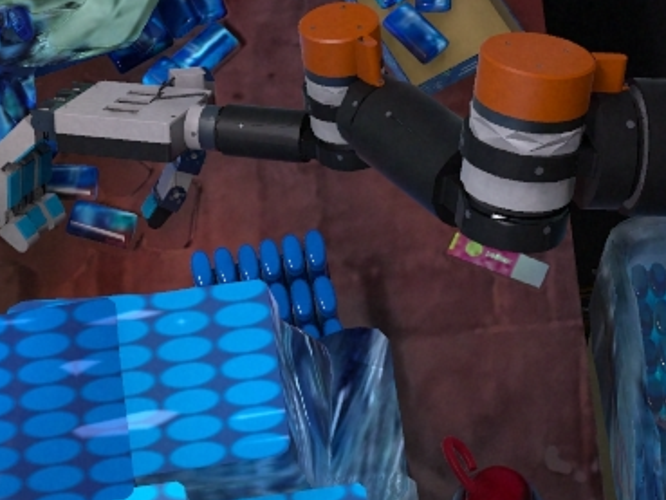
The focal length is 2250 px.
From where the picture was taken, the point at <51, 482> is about 1.44 m away.
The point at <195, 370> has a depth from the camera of 1.47 m.
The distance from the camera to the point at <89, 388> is 1.47 m.
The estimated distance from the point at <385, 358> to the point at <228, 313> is 0.22 m.
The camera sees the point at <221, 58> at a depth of 2.22 m.
